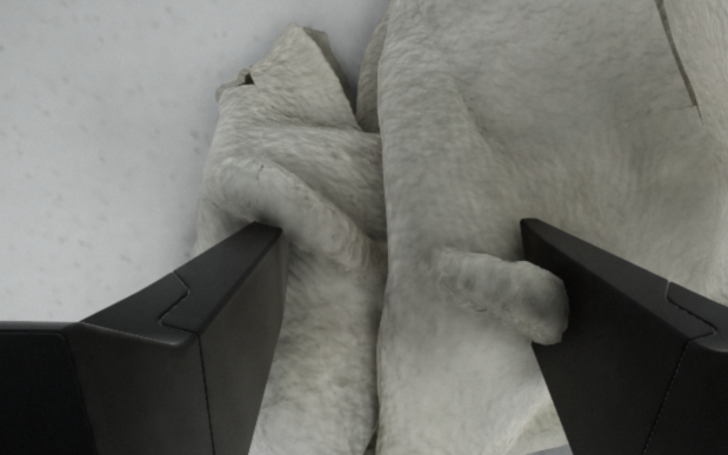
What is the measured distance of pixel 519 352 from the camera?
4.06 inches

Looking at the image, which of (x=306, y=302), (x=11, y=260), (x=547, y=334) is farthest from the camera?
(x=11, y=260)

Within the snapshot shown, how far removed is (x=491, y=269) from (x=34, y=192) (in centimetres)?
13.9

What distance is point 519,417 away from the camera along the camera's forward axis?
118 millimetres

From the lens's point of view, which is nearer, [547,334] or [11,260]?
[547,334]

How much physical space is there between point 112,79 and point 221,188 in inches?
3.66

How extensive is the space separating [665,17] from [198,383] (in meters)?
0.13

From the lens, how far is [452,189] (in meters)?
0.10

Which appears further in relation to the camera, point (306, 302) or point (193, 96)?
point (193, 96)

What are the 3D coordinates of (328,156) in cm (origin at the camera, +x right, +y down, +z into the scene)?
(-0.8, -1.5, 11.9)

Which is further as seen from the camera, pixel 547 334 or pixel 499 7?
pixel 499 7

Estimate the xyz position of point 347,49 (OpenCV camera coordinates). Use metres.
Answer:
(-0.005, -0.054, 0.168)

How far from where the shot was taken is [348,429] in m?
0.12

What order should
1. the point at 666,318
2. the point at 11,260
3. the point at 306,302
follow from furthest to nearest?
the point at 11,260
the point at 306,302
the point at 666,318

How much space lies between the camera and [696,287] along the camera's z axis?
0.14 meters

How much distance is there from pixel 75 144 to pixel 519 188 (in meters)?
0.13

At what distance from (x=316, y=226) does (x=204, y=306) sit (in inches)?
1.38

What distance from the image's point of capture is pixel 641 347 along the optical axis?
0.07 metres

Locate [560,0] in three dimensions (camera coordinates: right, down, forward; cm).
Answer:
(4.5, -5.3, 12.8)

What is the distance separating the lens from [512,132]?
4.74 inches

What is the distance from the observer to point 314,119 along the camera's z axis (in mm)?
144

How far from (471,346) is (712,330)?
0.144 feet

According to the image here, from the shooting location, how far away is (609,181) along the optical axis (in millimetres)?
124
